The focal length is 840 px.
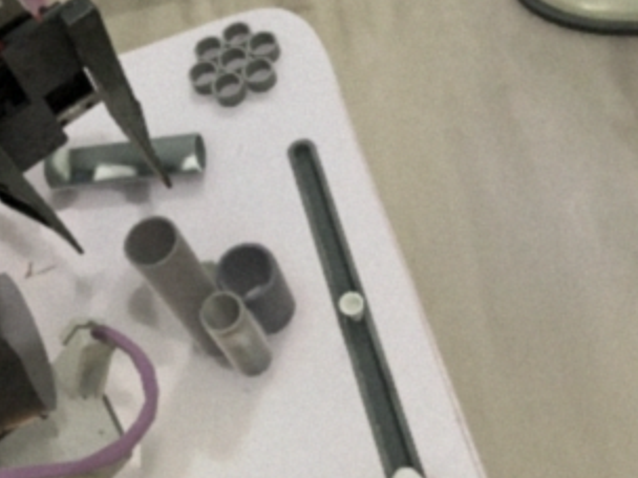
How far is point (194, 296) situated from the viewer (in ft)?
1.617

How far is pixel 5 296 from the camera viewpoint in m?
0.302

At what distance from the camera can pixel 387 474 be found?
20.28 inches

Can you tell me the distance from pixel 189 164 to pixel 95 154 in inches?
3.02

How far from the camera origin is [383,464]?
0.518 meters

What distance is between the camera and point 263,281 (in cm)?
58.5

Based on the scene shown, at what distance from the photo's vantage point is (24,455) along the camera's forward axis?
0.369 m

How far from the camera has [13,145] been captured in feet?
1.670

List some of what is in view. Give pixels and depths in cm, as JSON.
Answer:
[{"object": "pipe", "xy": [179, 292], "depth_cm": 48.1}]

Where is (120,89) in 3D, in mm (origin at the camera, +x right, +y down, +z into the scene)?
(-120, -90, 489)

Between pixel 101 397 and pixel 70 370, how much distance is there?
0.023 m

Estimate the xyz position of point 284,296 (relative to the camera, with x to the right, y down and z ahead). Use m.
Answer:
(-0.024, 0.037, 0.548)

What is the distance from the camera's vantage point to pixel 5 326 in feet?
0.933
